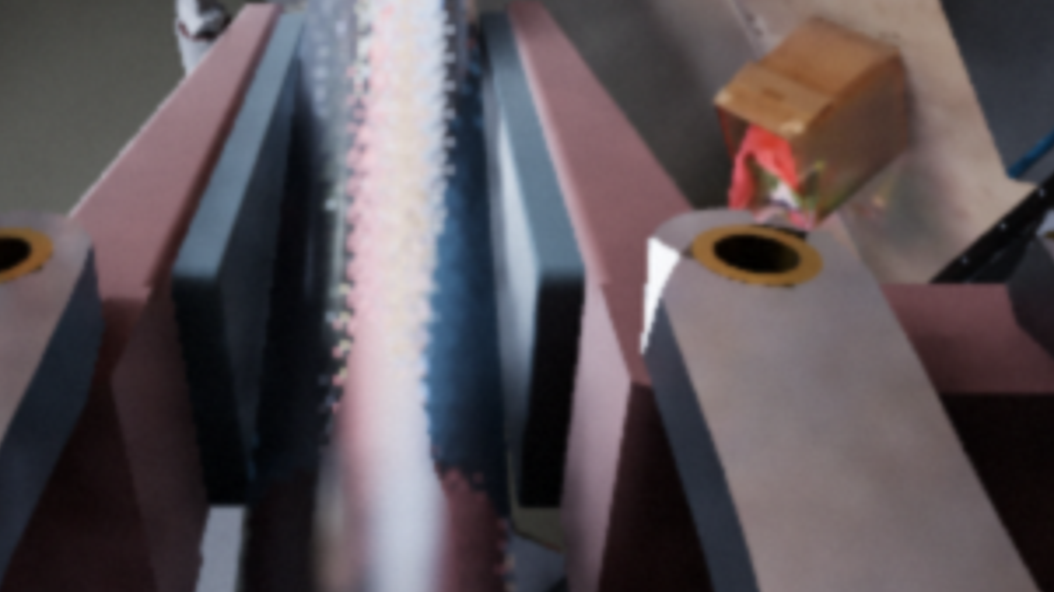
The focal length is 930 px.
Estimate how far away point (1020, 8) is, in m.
0.820
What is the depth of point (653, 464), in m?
0.046
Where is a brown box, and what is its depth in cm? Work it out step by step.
Pixel: (807, 89)
Endpoints: (767, 52), (875, 177)
Size in pixels = sqrt((875 - 767)^2 + (177 - 52)^2) = 165 px
Physical size: about 31.5 cm
Depth = focal length * physical size / size in pixels = 930 * 31.5 / 165 = 177.5 cm
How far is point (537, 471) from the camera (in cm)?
6.4
